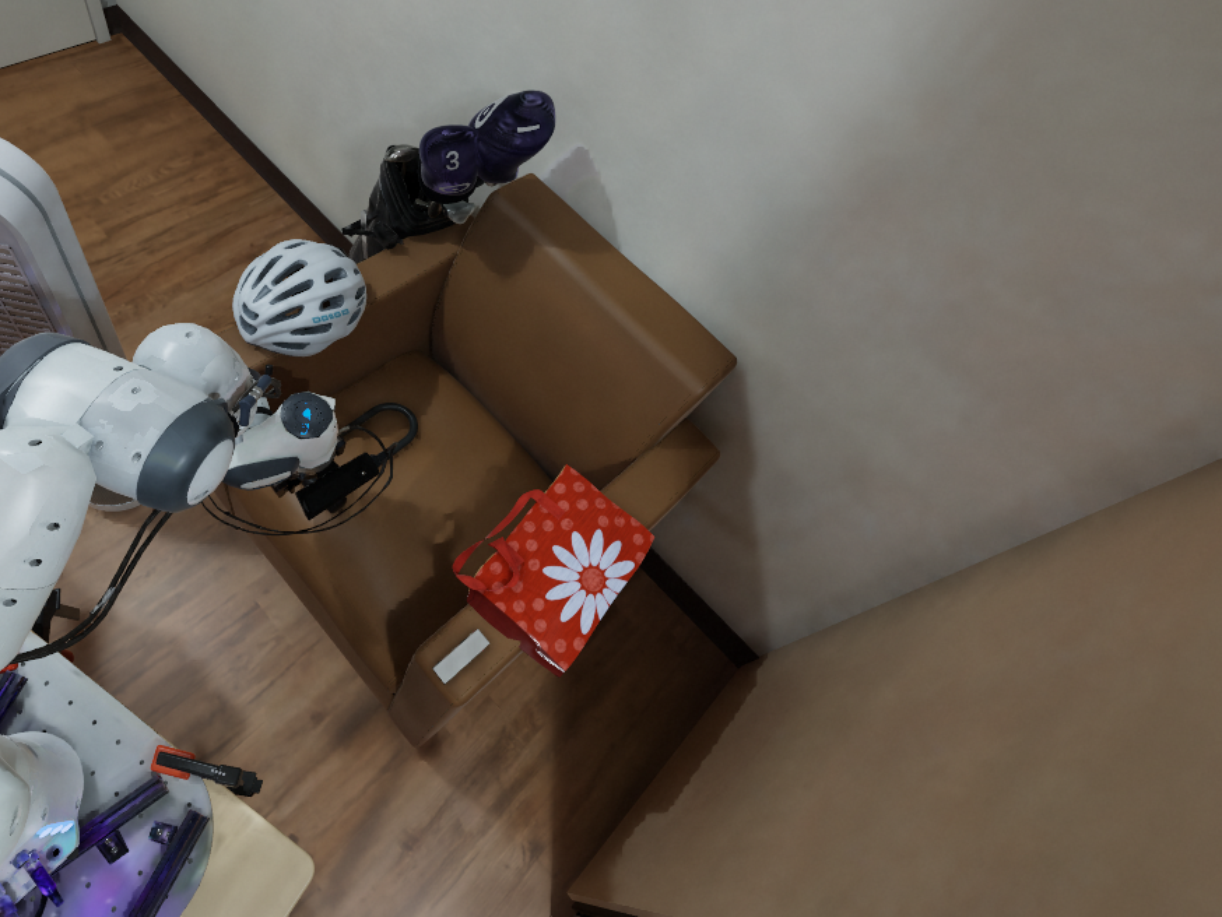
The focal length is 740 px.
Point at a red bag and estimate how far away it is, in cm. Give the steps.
Position in the image: (579, 565)
Edge pixels: (498, 630), (606, 496)
Size in the image = √((606 - 498)² + (630 - 496)²) = 172 px
Physical size ≈ 29.0 cm
Depth = focal length · physical size / size in the image = 740 · 29.0 / 172 = 124.8 cm
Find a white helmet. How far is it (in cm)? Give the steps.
Position in the image: (263, 327)
Edge pixels: (239, 283), (361, 313)
Size in the image = √((361 - 239)² + (313 - 283)²) = 126 px
Physical size ≈ 21.6 cm
Depth = focal length · physical size / size in the image = 740 · 21.6 / 126 = 126.9 cm
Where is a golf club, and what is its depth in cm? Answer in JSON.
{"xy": [449, 182], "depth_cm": 123.2}
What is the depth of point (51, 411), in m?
0.626
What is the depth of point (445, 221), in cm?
153.2
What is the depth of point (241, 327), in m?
1.298
